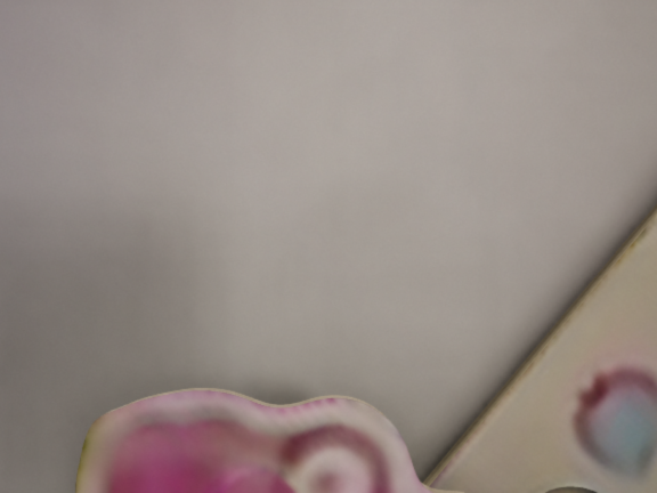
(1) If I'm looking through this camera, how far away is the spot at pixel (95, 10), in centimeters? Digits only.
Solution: 16.9
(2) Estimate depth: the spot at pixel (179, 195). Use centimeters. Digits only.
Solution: 16.8
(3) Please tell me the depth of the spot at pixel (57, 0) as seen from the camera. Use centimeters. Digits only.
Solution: 16.9
